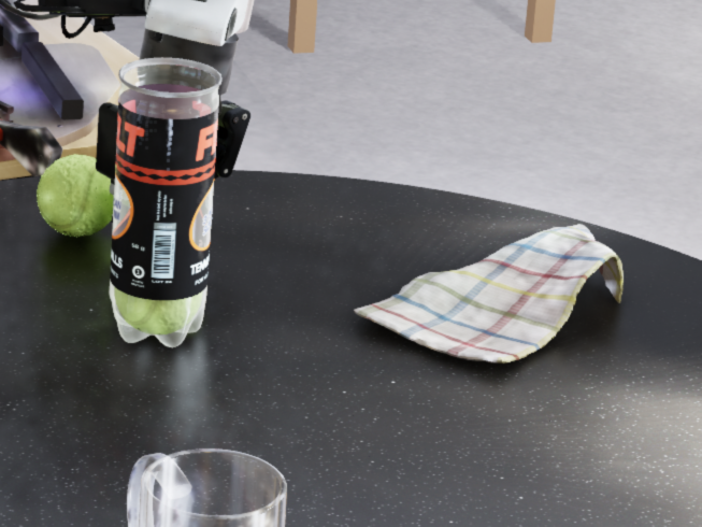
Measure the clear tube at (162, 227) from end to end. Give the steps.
Real size ~ 21.5 cm
Endpoints: (158, 339), (170, 58)
Size in the image = sqrt((170 - 158)**2 + (339 - 58)**2) = 281 px
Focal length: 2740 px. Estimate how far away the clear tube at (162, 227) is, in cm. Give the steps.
Depth = focal length * real size / size in the image = 2740 * 21.5 / 281 = 209.6 cm
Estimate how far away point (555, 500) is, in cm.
191.7
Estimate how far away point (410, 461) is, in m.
1.957
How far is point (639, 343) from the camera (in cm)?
216.4
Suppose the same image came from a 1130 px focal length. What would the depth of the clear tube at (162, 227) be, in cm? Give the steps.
Depth = focal length * real size / size in the image = 1130 * 21.5 / 281 = 86.5 cm
